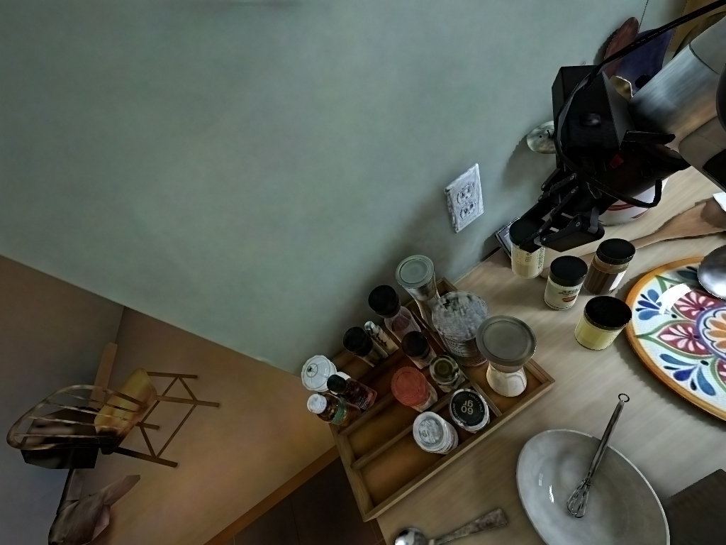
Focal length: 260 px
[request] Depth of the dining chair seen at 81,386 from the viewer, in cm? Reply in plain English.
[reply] From where the picture was taken, the dining chair seen at 81,386 is about 131.6 cm away.
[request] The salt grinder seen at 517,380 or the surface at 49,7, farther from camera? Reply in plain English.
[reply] Seen from the camera, of the salt grinder seen at 517,380 and the surface at 49,7 the further one is the salt grinder seen at 517,380.
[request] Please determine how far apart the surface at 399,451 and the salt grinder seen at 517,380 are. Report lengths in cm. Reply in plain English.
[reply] In the real scene, the surface at 399,451 and the salt grinder seen at 517,380 are separated by 23.9 cm, point to point.
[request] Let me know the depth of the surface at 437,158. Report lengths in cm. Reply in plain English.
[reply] The surface at 437,158 lies at roughly 38.8 cm from the camera.
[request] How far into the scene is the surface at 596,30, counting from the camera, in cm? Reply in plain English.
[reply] The z-distance from the camera to the surface at 596,30 is 37.9 cm.
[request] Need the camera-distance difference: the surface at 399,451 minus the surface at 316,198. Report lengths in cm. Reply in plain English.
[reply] The depth gap between the surface at 316,198 and the farther surface at 399,451 is 12.5 cm.
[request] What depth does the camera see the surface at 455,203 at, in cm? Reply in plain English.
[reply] The estimated depth of the surface at 455,203 from the camera is 45.6 cm.
